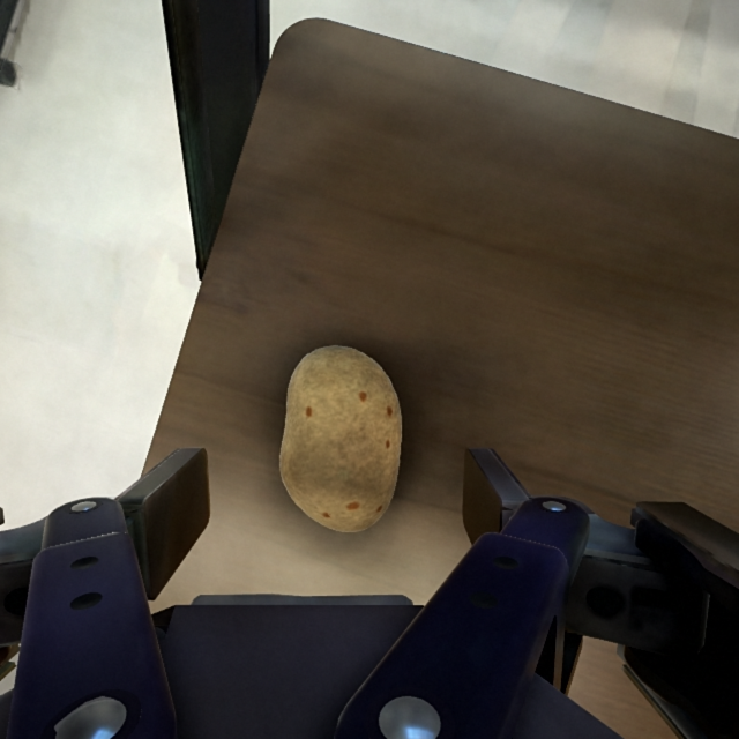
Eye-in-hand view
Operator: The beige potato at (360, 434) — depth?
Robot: about 14.7cm
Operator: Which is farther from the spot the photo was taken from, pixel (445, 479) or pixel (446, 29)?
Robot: pixel (446, 29)
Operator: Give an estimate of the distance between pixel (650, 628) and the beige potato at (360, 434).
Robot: about 8.6cm
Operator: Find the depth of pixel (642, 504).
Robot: about 8.5cm
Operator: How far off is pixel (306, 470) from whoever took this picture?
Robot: about 14.7cm
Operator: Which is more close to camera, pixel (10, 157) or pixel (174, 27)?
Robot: pixel (174, 27)
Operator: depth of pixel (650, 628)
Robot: about 7.9cm
